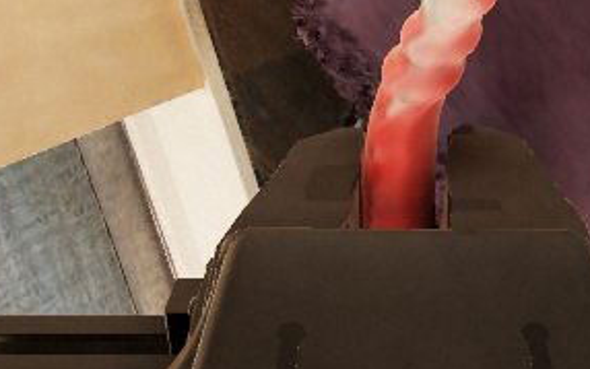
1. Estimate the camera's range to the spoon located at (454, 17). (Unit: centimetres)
10.7
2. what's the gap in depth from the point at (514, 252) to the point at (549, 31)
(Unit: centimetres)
7.9
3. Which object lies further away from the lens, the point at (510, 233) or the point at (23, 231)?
point at (23, 231)
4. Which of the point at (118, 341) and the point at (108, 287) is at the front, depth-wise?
point at (118, 341)
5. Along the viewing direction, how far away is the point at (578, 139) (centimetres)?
14.8
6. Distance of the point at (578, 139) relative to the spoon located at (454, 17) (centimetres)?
5.2
